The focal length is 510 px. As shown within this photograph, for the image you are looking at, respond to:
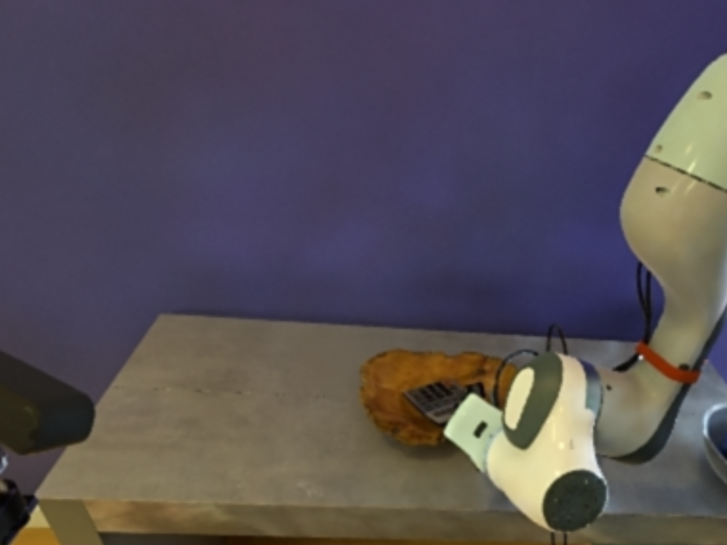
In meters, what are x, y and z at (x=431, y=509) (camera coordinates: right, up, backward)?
(0.105, -0.355, -0.723)

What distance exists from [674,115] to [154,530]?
34.07 inches

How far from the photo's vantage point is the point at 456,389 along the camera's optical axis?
880 millimetres

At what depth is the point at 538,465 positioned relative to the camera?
47.3 cm

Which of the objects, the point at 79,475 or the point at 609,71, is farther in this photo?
the point at 609,71

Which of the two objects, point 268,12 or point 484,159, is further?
point 484,159

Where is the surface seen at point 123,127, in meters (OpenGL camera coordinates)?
(-0.391, 0.238, -0.936)

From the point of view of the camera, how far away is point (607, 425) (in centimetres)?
48.8

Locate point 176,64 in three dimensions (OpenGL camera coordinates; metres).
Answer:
(-0.284, 0.324, -0.880)

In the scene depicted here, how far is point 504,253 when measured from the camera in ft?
3.340

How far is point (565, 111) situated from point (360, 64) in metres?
0.359

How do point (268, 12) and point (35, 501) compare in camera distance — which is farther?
point (268, 12)

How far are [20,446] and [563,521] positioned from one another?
1.425 feet

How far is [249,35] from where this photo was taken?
0.850 metres

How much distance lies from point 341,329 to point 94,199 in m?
0.512

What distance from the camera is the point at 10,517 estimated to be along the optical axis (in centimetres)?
35.0

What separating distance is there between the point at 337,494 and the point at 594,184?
71.7 centimetres

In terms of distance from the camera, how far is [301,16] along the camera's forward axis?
831 mm

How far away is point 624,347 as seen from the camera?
1064 millimetres

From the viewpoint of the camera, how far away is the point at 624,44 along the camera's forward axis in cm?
81.4

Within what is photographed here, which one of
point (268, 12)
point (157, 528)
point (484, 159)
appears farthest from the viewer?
point (484, 159)

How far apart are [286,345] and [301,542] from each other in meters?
0.756

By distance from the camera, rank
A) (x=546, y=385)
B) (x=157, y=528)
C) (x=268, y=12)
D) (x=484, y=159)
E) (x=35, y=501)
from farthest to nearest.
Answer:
1. (x=484, y=159)
2. (x=268, y=12)
3. (x=157, y=528)
4. (x=546, y=385)
5. (x=35, y=501)
